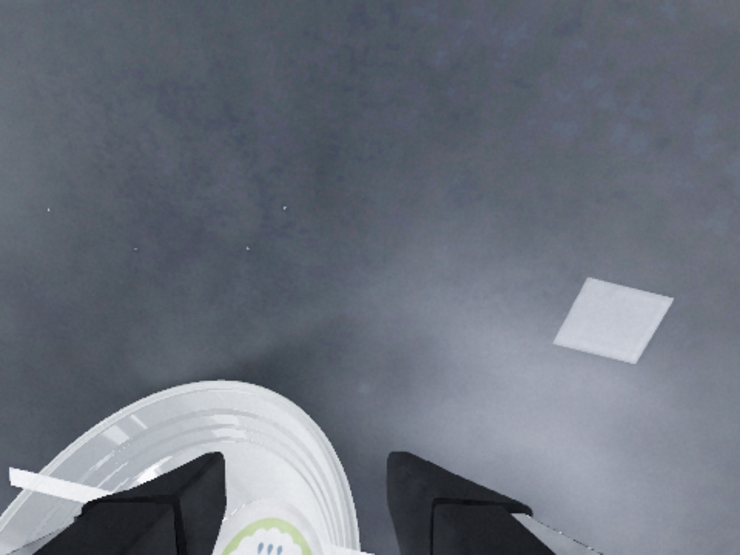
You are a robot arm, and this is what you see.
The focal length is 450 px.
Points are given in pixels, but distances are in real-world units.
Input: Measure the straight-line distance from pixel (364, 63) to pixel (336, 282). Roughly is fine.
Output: 2 inches
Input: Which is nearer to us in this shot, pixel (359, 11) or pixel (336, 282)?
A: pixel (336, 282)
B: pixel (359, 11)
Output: B
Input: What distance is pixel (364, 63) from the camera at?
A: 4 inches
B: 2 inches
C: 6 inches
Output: A
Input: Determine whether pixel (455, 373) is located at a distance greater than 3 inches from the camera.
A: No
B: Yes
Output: B
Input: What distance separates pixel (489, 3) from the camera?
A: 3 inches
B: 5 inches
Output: A
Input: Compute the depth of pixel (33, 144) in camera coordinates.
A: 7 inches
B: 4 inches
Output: B
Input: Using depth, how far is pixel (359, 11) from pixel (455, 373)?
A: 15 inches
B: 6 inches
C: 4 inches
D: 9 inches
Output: C
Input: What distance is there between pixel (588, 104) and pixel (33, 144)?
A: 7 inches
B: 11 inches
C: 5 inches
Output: C
